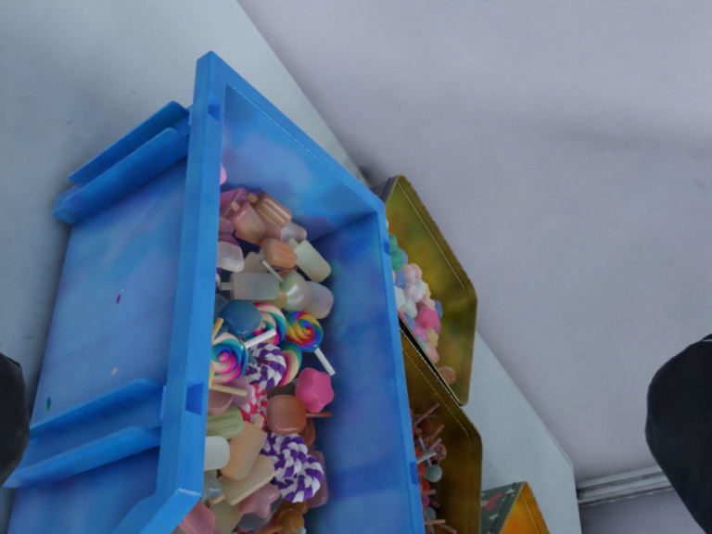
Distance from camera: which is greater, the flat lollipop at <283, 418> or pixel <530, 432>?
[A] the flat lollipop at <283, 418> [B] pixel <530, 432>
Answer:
[B] pixel <530, 432>
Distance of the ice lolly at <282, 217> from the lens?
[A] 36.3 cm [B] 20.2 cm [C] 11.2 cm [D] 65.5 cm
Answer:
[A] 36.3 cm
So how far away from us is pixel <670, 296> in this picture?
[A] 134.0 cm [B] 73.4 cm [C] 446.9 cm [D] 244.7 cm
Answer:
[B] 73.4 cm
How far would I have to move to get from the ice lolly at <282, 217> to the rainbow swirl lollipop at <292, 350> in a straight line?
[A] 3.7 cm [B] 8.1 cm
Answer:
[B] 8.1 cm
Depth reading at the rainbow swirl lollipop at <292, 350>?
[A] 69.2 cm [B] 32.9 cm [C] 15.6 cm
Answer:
[B] 32.9 cm
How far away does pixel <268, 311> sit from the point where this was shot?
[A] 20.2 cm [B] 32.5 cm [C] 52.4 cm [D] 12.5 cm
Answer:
[B] 32.5 cm
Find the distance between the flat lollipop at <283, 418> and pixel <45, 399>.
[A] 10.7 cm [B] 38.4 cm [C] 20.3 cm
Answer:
[A] 10.7 cm
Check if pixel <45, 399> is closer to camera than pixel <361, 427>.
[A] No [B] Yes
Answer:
[B] Yes
